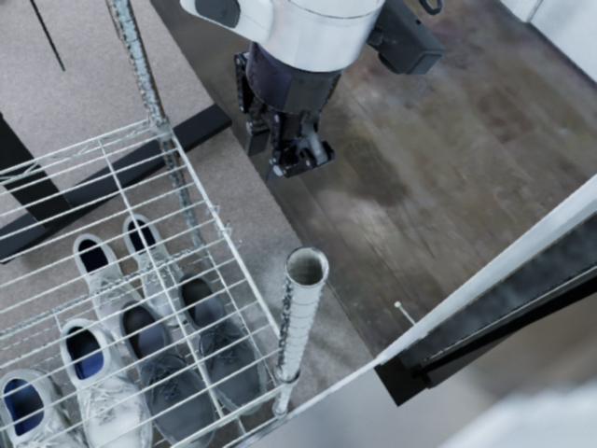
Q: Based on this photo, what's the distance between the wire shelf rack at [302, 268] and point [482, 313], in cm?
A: 52.3 cm
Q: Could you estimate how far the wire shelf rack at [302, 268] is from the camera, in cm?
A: 25.0 cm
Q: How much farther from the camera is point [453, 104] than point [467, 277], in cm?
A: 26.2 cm
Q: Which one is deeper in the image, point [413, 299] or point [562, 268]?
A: Point [413, 299]
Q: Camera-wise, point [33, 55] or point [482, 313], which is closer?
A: Point [482, 313]
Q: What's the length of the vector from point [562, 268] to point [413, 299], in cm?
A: 67.2 cm
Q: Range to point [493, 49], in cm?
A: 157.6 cm
